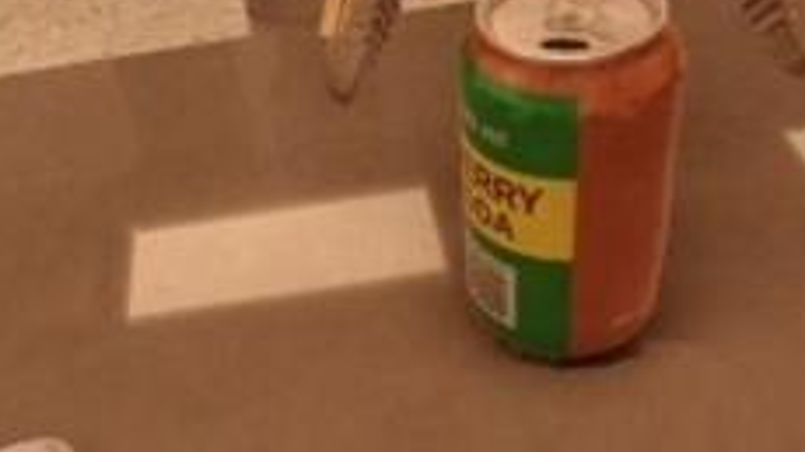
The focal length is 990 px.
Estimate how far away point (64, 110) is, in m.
0.508
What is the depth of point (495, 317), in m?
0.341
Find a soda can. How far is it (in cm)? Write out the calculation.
Pixel: (572, 113)
Edge pixels: (462, 159), (674, 159)
Size in pixels = 674 - 462 = 212 px
Physical size ≈ 6.3 cm
Depth = focal length · physical size / size in pixels = 990 · 6.3 / 212 = 29.4 cm
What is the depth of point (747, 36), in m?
0.483
